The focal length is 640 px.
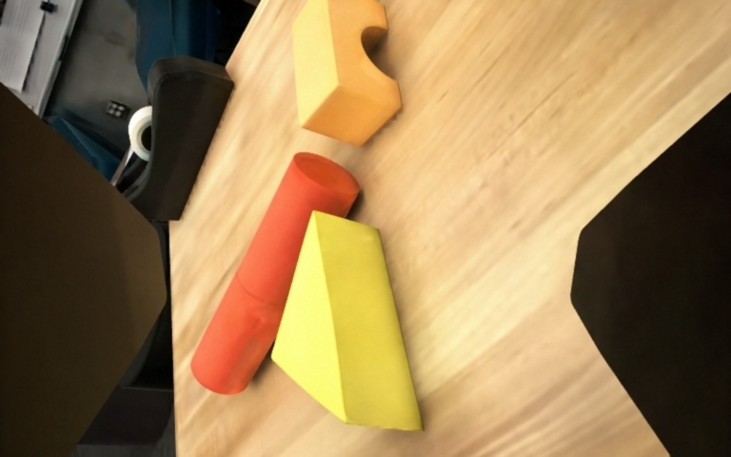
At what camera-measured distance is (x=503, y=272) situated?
0.246 m

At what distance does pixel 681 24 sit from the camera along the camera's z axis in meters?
0.204

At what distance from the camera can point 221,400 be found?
0.440 m

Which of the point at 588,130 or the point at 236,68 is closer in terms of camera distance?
the point at 588,130

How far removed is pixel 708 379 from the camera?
0.060 meters

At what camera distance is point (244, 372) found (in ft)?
1.252

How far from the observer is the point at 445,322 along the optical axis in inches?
10.53

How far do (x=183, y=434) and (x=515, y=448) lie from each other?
0.332 meters

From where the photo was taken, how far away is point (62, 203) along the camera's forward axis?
0.065m

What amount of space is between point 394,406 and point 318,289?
0.059 meters

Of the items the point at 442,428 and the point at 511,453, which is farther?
the point at 442,428

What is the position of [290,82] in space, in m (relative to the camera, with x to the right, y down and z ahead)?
(-0.052, -0.102, 0.452)

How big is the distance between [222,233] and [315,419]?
211 mm

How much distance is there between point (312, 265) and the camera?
0.953 ft

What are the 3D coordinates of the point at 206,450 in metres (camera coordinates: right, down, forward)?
(-0.110, 0.153, 0.444)

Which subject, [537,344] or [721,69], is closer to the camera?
[721,69]

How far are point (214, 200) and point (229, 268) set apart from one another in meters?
0.082
